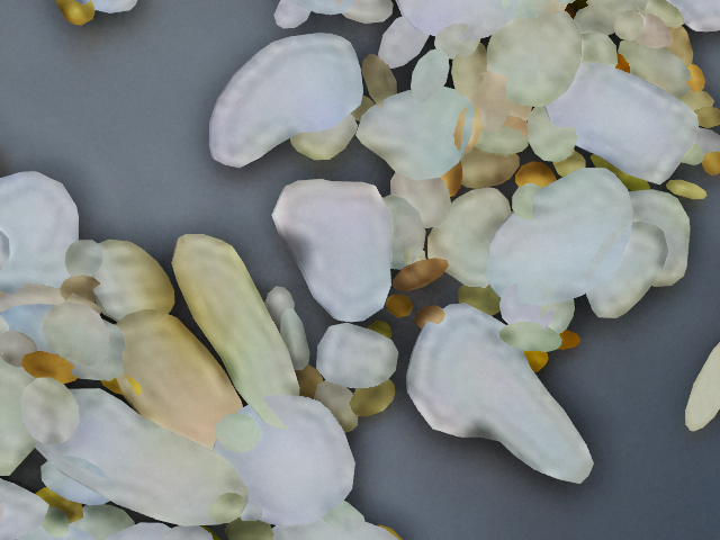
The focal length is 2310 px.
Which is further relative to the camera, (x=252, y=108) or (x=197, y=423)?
(x=252, y=108)

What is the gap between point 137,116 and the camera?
49.5cm

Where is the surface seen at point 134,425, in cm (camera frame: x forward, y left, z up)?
(45.6, 4.5, -3.1)

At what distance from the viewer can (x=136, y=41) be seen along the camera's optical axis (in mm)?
503

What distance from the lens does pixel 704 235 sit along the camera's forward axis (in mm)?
480

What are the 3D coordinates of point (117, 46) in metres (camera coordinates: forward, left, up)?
(0.502, 0.053, 0.049)

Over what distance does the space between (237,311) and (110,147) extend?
5.1cm

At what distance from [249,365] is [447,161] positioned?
60 mm

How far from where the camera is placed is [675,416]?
1.524 ft

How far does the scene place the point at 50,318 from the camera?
1.481 feet

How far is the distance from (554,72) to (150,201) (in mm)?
89

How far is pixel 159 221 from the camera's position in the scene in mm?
486

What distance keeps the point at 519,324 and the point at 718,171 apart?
0.181 feet

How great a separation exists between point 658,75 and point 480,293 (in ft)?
0.202

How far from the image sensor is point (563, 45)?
484mm

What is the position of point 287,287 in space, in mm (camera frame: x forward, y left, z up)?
(479, 15, -4)

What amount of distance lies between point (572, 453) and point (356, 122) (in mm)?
90

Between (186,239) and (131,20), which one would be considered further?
(131,20)

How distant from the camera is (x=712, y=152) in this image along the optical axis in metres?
0.485

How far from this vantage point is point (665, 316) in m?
0.473

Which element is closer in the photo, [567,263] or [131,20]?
[567,263]
